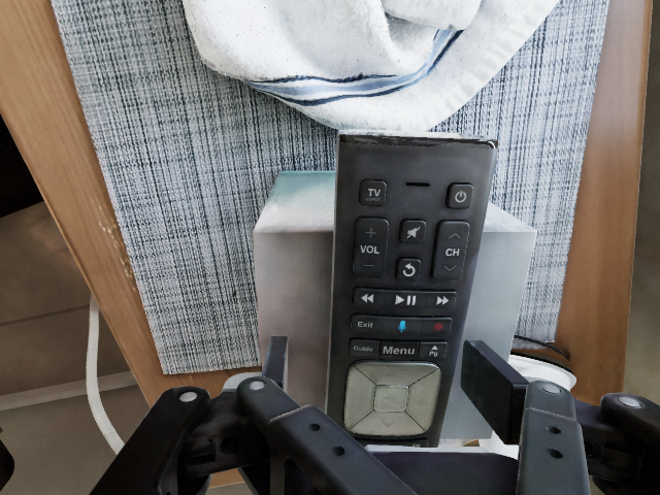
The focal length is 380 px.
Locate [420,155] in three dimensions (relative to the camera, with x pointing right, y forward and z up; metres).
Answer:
(0.027, 0.117, 0.028)

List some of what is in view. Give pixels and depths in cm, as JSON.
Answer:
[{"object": "black remote", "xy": [383, 300], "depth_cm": 13.0}]

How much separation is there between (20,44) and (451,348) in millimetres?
302

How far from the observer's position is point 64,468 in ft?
2.615

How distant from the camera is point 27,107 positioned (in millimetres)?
244

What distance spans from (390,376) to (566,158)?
216 mm

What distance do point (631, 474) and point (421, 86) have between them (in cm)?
21.2

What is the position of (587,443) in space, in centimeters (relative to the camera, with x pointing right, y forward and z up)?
(7.2, 11.2, -5.5)

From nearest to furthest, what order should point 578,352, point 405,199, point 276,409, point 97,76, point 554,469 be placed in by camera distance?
point 554,469
point 276,409
point 405,199
point 97,76
point 578,352

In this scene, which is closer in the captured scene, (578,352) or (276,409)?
(276,409)

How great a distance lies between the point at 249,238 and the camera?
28.4 centimetres

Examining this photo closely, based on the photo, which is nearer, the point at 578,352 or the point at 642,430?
the point at 642,430

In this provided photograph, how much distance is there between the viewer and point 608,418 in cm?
11.1

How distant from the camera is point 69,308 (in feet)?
3.224

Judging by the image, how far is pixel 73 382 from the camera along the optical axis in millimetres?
1067

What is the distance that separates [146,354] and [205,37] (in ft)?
0.822

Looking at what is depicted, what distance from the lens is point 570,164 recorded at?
0.885 feet

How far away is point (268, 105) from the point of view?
25.1cm
